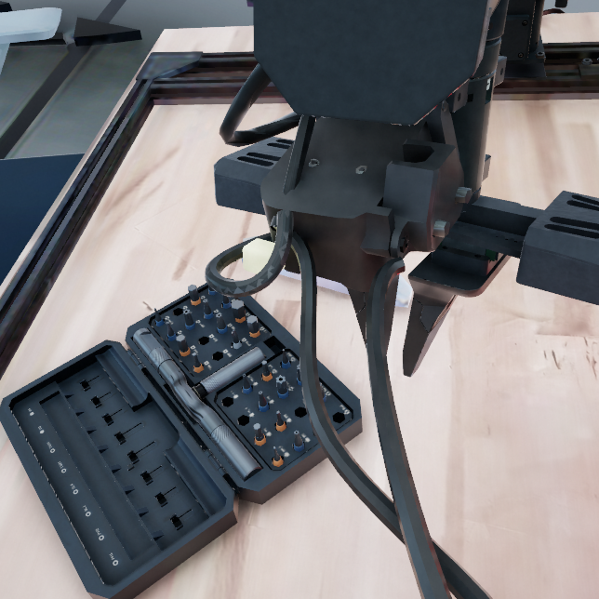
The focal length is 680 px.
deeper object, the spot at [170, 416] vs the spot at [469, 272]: the spot at [170, 416]
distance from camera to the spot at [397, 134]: 24 centimeters
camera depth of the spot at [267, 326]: 46 centimeters
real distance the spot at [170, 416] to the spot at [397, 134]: 25 centimeters
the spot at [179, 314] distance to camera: 49 centimeters
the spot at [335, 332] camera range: 48 centimeters
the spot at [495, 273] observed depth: 28 centimeters
